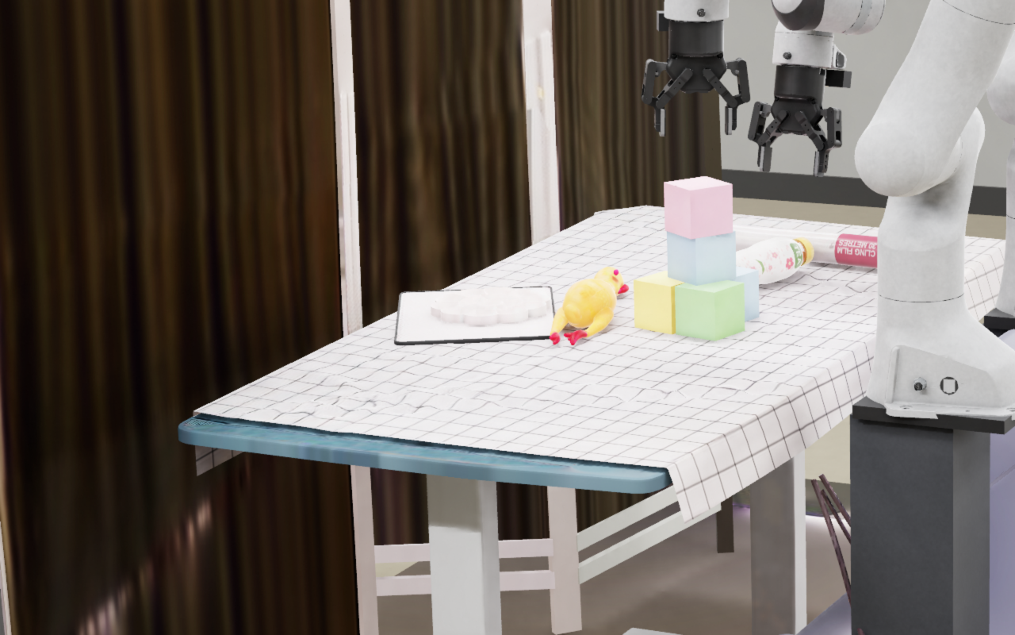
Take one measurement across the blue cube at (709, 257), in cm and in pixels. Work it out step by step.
Actual span ~ 9.8 cm
Edge pixels: (667, 258), (735, 257)
Span in the image = sqrt((735 - 667)**2 + (258 - 257)**2) = 68 px
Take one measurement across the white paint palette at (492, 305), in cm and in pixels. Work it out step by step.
Actual span ~ 17.8 cm
Edge pixels: (430, 305), (551, 305)
Span in the image = 551 - 430 = 121 px
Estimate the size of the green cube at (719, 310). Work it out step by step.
Actual span ~ 9.8 cm
Edge pixels: (675, 311), (744, 310)
Span in the image = sqrt((744 - 675)**2 + (311 - 310)**2) = 69 px
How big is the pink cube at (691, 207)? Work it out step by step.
Actual span ~ 9.9 cm
Edge pixels: (664, 208), (732, 206)
Span in the image = sqrt((732 - 664)**2 + (208 - 206)**2) = 68 px
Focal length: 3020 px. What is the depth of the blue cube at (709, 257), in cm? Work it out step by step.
Depth = focal length * actual span / span in the image = 3020 * 9.8 / 68 = 435.2 cm
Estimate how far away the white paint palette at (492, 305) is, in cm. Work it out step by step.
Depth = focal length * actual span / span in the image = 3020 * 17.8 / 121 = 444.3 cm
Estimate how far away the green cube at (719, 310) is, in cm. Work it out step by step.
Depth = focal length * actual span / span in the image = 3020 * 9.8 / 69 = 428.9 cm
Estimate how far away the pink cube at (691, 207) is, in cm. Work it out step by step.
Depth = focal length * actual span / span in the image = 3020 * 9.9 / 68 = 439.7 cm
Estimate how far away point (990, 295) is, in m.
4.672
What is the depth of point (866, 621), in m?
3.933
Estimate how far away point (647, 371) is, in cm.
411.0
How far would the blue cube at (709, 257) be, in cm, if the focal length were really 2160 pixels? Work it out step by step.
Depth = focal length * actual span / span in the image = 2160 * 9.8 / 68 = 311.3 cm
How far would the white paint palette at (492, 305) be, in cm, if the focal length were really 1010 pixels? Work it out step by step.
Depth = focal length * actual span / span in the image = 1010 * 17.8 / 121 = 148.6 cm
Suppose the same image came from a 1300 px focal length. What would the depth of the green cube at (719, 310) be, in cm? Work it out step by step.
Depth = focal length * actual span / span in the image = 1300 * 9.8 / 69 = 184.6 cm
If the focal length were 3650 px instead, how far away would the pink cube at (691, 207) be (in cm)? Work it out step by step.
Depth = focal length * actual span / span in the image = 3650 * 9.9 / 68 = 531.4 cm
